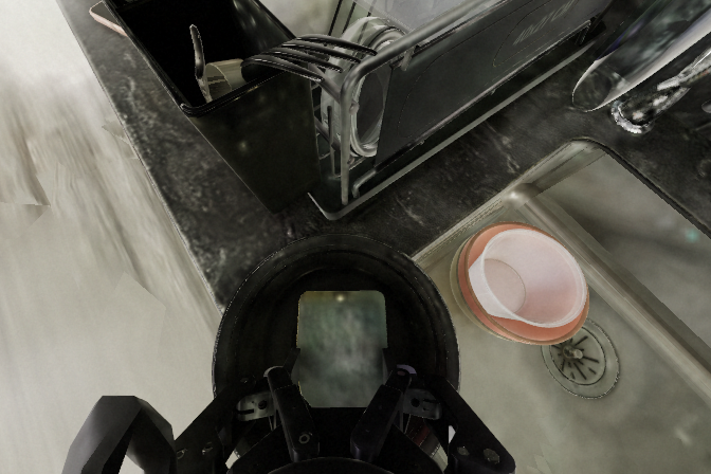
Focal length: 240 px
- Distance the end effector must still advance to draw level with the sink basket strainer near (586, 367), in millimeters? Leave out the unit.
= 166
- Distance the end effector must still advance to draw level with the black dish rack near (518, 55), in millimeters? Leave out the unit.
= 13
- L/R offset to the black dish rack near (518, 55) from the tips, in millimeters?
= right 153
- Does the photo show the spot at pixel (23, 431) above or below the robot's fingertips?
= below
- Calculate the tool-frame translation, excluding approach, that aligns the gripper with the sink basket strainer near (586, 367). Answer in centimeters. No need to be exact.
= right 37 and down 11
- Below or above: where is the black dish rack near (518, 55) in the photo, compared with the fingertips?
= above
